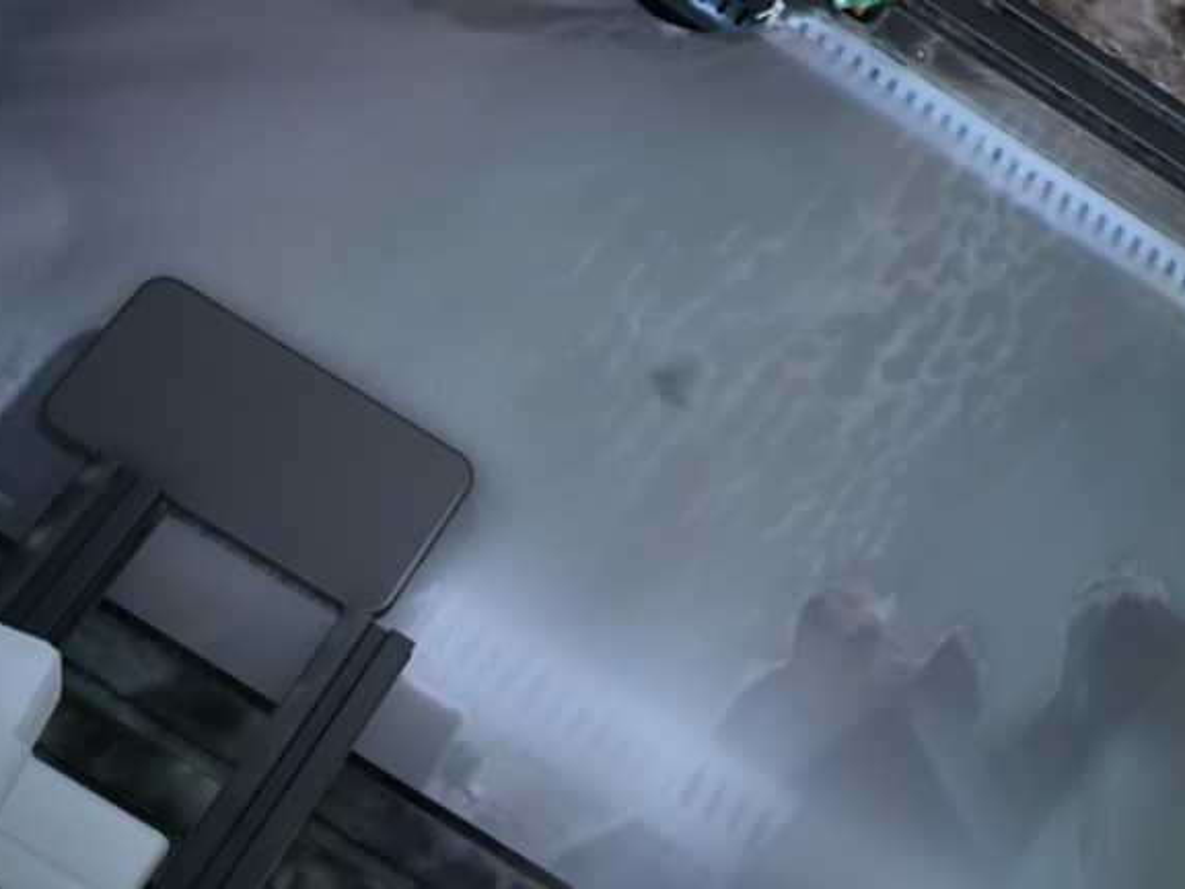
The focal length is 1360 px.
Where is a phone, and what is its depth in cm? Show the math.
Position in the image: (293, 480)
Edges: (90, 342), (430, 551)
Apparent size = √((430 - 90)² + (551 - 342)²) = 399 px
Actual size ≈ 16.0 cm
Depth = focal length · actual size / apparent size = 1360 · 16.0 / 399 = 54.5 cm
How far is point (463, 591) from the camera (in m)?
0.560
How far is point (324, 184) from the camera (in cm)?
60.8
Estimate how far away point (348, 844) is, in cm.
52.4
